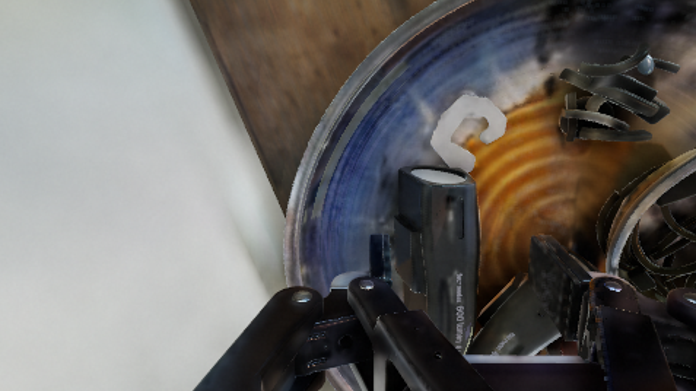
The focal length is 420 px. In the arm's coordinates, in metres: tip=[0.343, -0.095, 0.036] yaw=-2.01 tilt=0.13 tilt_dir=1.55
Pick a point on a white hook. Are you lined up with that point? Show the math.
White hook: pixel (464, 110)
Going straight down, the gripper lands at: (454, 223)
Gap right in the picture ≈ 0.003 m
Gap up in the picture ≈ 0.048 m
Picture right, in the arm's axes = (cos(yaw), sin(yaw)) = (cos(-2.01), sin(-2.01)) = (-0.425, -0.905)
Picture up, in the arm's axes = (-sin(yaw), cos(yaw)) = (0.905, -0.425)
Move = gap right × picture right + gap up × picture up = 0.003 × (-0.425, -0.905) + 0.048 × (0.905, -0.425) = (0.042, -0.023) m
Target = tip + move = (0.343, -0.095) + (0.042, -0.023) = (0.385, -0.118) m
Length of the move = √(0.042² + (-0.023)²) = 0.048 m
Lined up (within 0.02 m)? 0.048 ≥ 0.02, so no
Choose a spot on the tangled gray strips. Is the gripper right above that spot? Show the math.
Tangled gray strips: pixel (587, 124)
Going straight down, the gripper lands at: (454, 223)
Gap right in the picture ≈ 0.059 m
Gap up in the picture ≈ 0.043 m
Picture right, in the arm's axes = (cos(yaw), sin(yaw)) = (cos(-2.01), sin(-2.01)) = (-0.425, -0.905)
Picture up, in the arm's axes = (-sin(yaw), cos(yaw)) = (0.905, -0.425)
Move = gap right × picture right + gap up × picture up = 0.059 × (-0.425, -0.905) + 0.043 × (0.905, -0.425) = (0.014, -0.072) m
Target = tip + move = (0.343, -0.095) + (0.014, -0.072) = (0.357, -0.167) m
Length of the move = √(0.014² + (-0.072)²) = 0.073 m
Lined up (within 0.02 m)? 0.073 ≥ 0.02, so no
